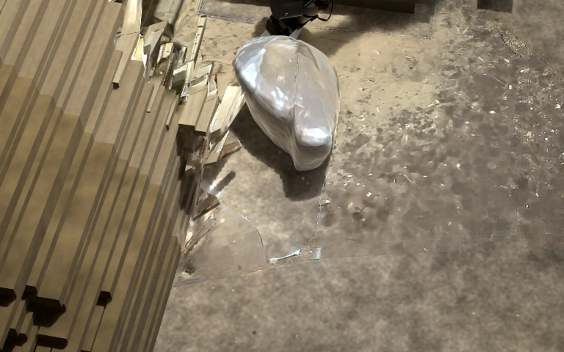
<question>I need the width of the translucent plastic bag near (x=276, y=95). Use m. Leave out the unit.</question>
<answer>0.21</answer>
<question>Please, the length of the translucent plastic bag near (x=276, y=95) (m)? Leave out the unit.</question>
<answer>0.31</answer>
